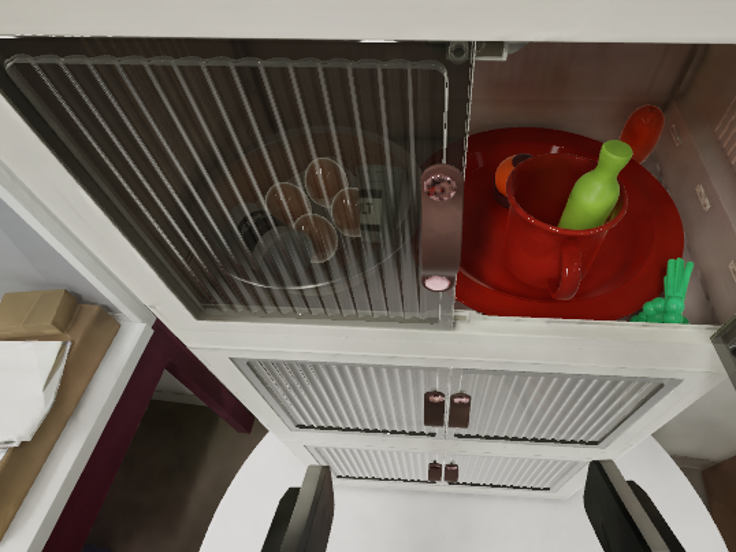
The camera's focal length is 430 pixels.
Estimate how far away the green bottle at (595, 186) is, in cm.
30.6
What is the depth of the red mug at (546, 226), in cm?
34.9
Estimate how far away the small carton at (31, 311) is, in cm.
91.9
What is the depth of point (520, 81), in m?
0.45
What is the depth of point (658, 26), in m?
0.14
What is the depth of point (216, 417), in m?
1.66
